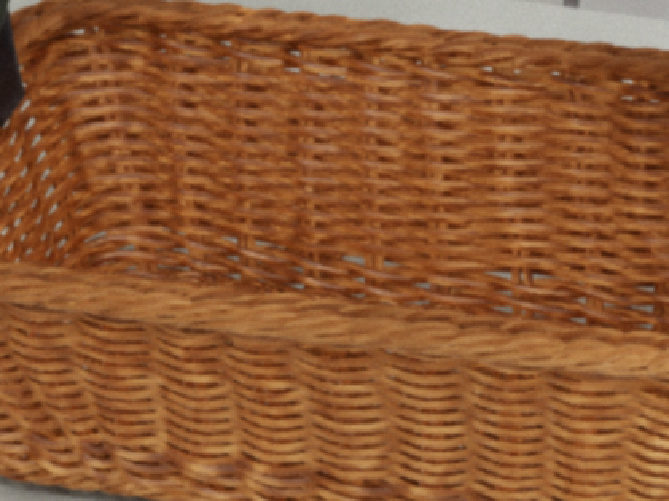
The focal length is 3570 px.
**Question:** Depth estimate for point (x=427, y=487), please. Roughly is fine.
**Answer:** That's 1.02 m.

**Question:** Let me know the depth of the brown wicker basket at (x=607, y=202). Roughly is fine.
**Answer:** The depth is 1.12 m.

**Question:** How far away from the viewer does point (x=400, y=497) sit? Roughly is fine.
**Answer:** The camera is 1.03 m from point (x=400, y=497).

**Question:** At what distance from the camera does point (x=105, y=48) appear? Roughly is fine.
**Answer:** Depth: 1.16 m.

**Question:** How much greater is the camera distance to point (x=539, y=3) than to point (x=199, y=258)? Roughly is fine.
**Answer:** by 0.24 m

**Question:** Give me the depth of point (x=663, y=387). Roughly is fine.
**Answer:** Close to 0.96 m.

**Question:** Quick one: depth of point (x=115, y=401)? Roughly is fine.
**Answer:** Estimated at 1.04 m.

